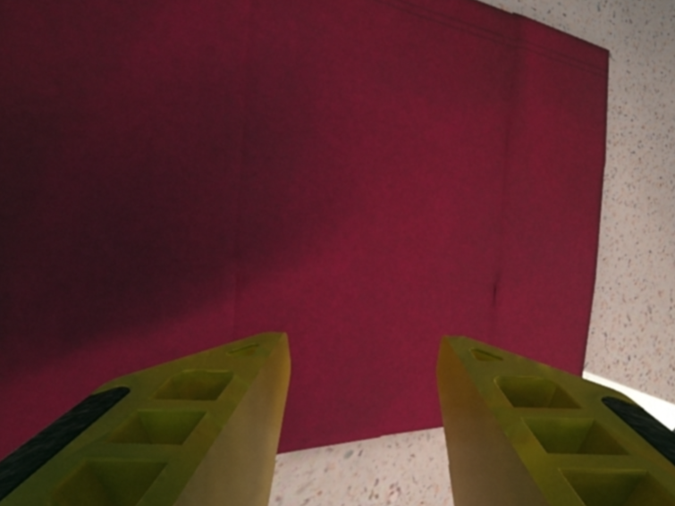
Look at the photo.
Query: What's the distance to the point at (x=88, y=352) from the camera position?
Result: 5.6 inches
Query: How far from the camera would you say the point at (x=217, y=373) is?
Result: 2.9 inches
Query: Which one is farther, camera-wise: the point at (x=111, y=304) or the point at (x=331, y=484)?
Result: The point at (x=331, y=484)
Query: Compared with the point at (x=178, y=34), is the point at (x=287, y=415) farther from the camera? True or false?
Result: True
